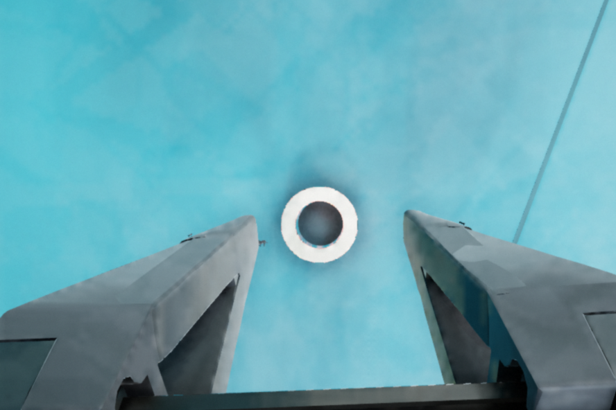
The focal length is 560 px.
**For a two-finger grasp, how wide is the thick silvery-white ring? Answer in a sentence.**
For the thick silvery-white ring, the width is 1.0 inches.

